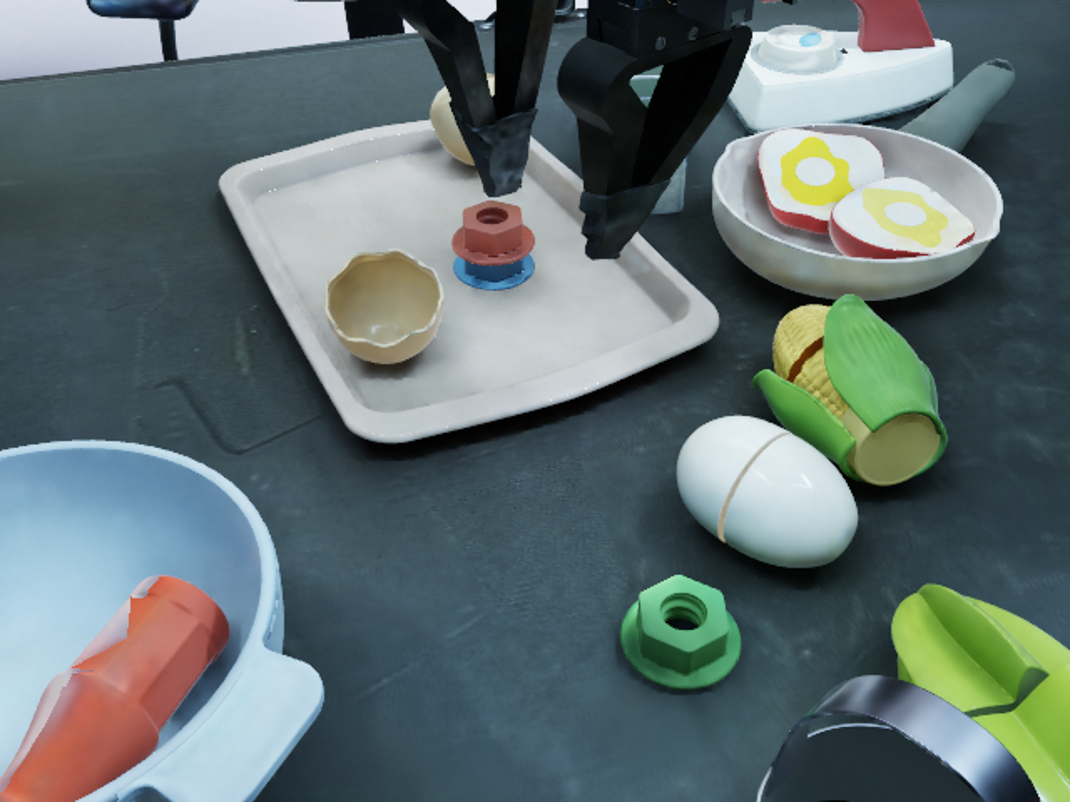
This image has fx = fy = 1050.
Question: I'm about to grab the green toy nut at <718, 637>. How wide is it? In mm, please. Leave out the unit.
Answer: 31

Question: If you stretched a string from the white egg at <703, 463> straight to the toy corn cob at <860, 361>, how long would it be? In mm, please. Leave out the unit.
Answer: 64

